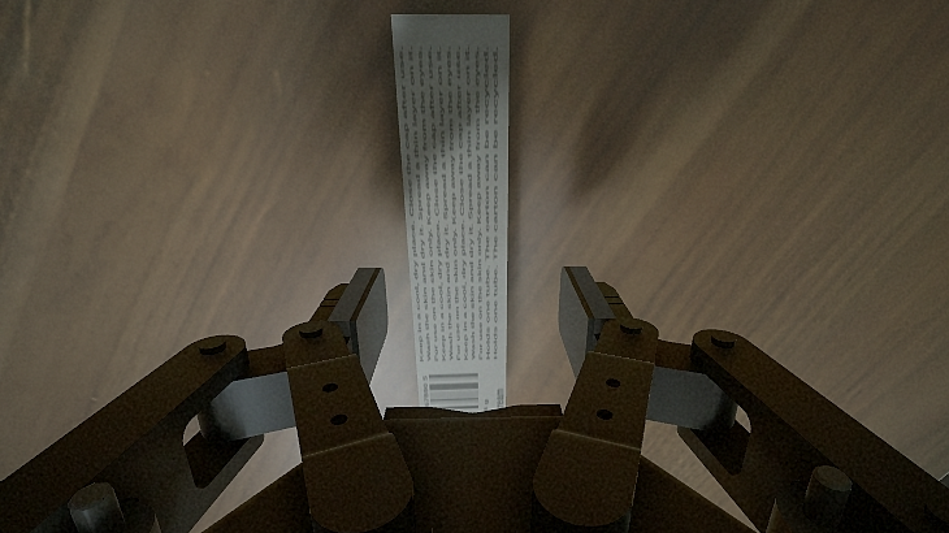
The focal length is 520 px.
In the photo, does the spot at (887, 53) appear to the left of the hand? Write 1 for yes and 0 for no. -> 0
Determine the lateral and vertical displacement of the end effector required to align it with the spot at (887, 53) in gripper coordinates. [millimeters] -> 139 right / 68 up
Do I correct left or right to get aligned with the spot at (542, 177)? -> right
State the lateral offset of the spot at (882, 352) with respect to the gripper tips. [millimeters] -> 174 right
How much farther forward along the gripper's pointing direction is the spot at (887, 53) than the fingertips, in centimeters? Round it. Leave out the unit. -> 4
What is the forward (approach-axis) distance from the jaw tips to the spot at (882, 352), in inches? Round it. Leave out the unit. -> 2
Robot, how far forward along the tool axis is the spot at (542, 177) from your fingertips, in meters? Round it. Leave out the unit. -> 0.04
